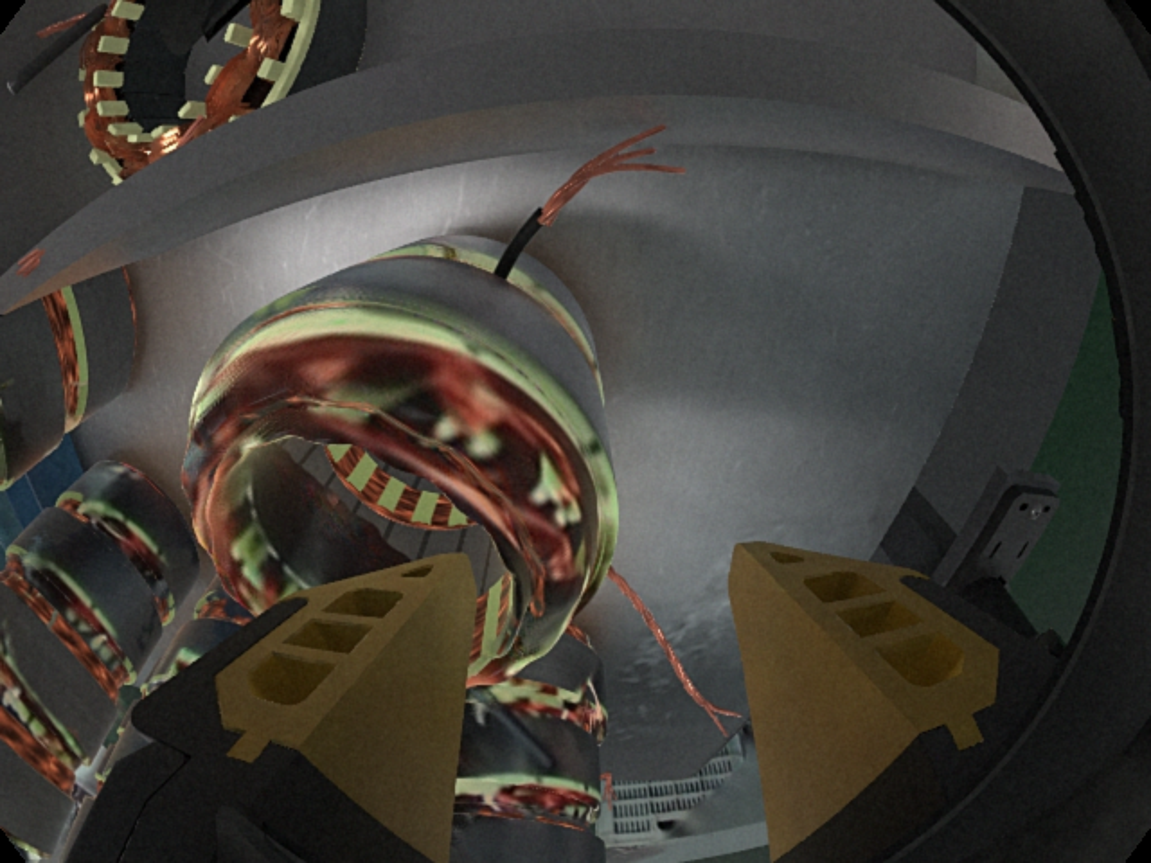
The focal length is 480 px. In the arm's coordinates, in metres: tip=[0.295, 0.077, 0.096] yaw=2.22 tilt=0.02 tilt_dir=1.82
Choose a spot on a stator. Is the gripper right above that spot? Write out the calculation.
Stator: at (72, 543)
Going straight down, the gripper lands at: (597, 535)
Gap right in the picture ~ -0.273 m
Gap up in the picture ~ -0.036 m
Picture right, in the arm's axes = (cos(yaw), sin(yaw)) = (cos(2.22), sin(2.22)) = (-0.605, 0.797)
Picture up, in the arm's axes = (-sin(yaw), cos(yaw)) = (-0.797, -0.605)
Move = gap right * picture right + gap up * picture up = -0.273 * (-0.605, 0.797) + (-0.036) * (-0.797, -0.605) = (0.194, -0.196) m
New position = tip + move = (0.295, 0.077) + (0.194, -0.196) = (0.489, -0.119) m
Length of the move = sqrt(0.194**2 + (-0.196)**2) = 0.276 m
Lined up (within 0.02 m)? 0.276 >= 0.02, so no
